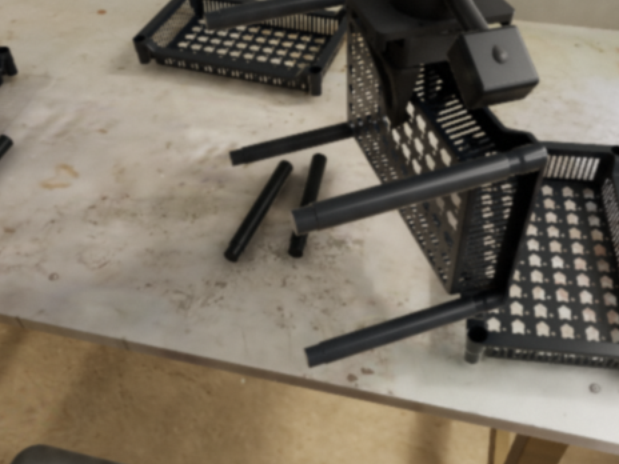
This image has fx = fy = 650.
What's the as-the-crow-flies distance from the long black rod at pixel (319, 170) to the point at (106, 218) (centimeters)? Format: JSON
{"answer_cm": 23.0}
What's the as-the-crow-flies distance from the black shelf rack at pixel (614, 167) to the point at (362, 331) (centimeters)? Format: JSON
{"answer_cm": 34.3}
What's the as-the-crow-flies distance from the point at (547, 210) to the point at (576, 91) (centimeters)? Format: JSON
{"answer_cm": 22.0}
